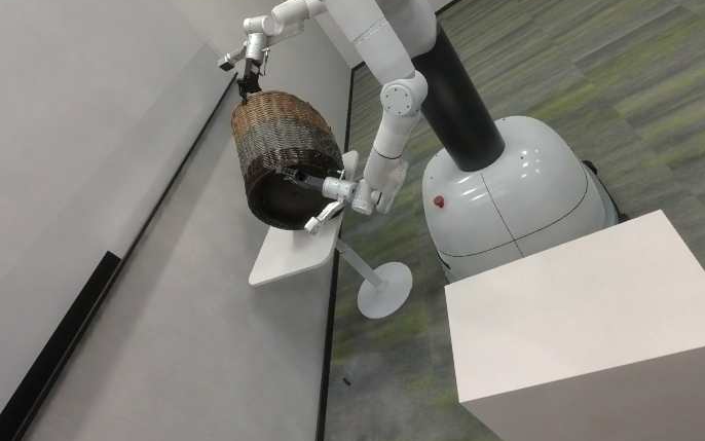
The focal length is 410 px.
1. Depth reading at the surface at 179,341? Round it. Tell me briefly.
4 ft, roughly.
2. Which is closer to where the photo was taken from, the surface at 227,376 or the surface at 670,290? Answer in a sentence.
I'd say the surface at 670,290.
3. Say the depth of the surface at 145,13. Round it. Answer in a sentence.
That's 6 ft.
4. Between the surface at 398,342 and the surface at 145,13, how far is it? Round it. Answer in a sentence.
It comes to 6 ft.
5. Work out how far the surface at 467,231 is from the camera's viewpoint. Round it. Tell me briefly.
4 ft.
6. distance from camera to the surface at 140,137? Round it. Tell me briefly.
Roughly 5 ft from the viewpoint.
7. 3 ft — is the surface at 398,342 closer than that to the camera? (Y/N)
N.
